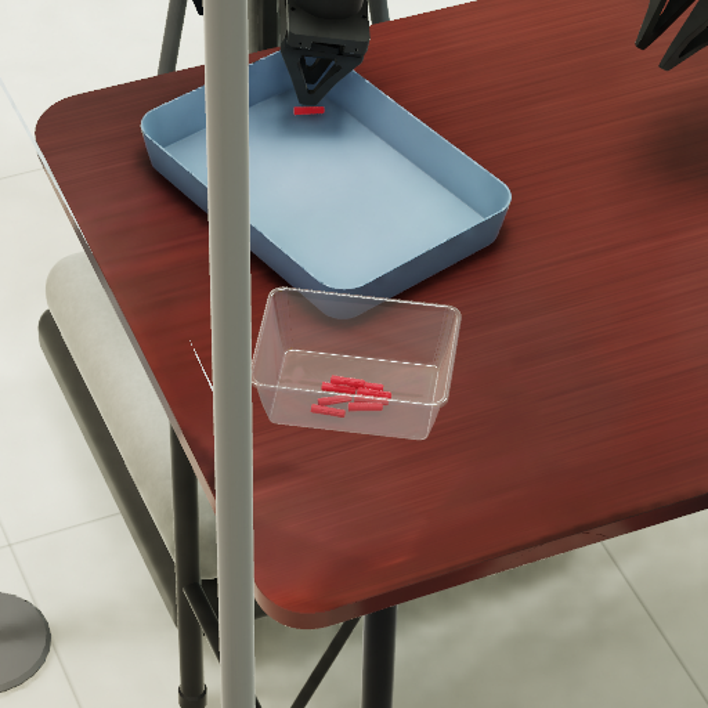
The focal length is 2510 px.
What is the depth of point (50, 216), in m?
3.123
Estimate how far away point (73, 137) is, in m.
2.061
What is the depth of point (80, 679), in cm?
259.2
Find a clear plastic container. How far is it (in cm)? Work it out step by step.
Pixel: (302, 335)
Endpoints: (254, 352), (452, 374)
Size in pixels = sqrt((452 - 254)**2 + (374 - 352)**2) = 199 px
Actual size ~ 14.4 cm
Depth = focal length * actual size / size in pixels = 2510 * 14.4 / 199 = 181.6 cm
